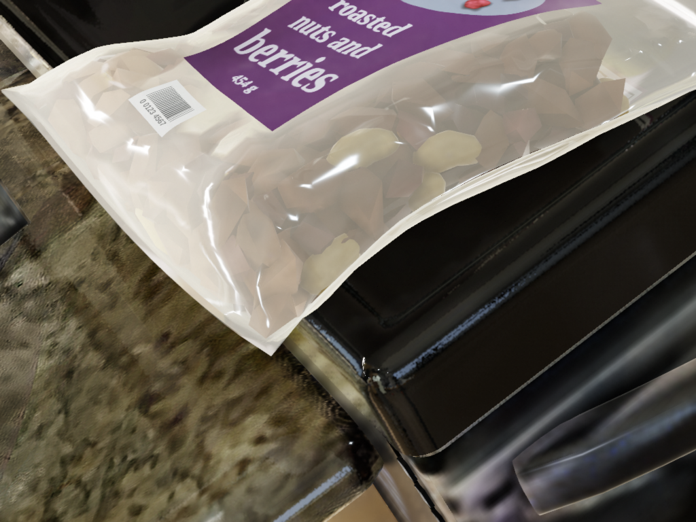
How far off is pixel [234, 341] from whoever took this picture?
Around 23.1 inches.
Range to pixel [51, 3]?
Around 28.4 inches.
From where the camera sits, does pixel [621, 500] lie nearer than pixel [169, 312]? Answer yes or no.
Yes.
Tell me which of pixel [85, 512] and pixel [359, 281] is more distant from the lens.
Pixel [85, 512].
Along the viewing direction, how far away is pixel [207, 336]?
Around 23.4 inches.
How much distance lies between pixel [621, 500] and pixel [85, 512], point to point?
Around 7.0 inches.
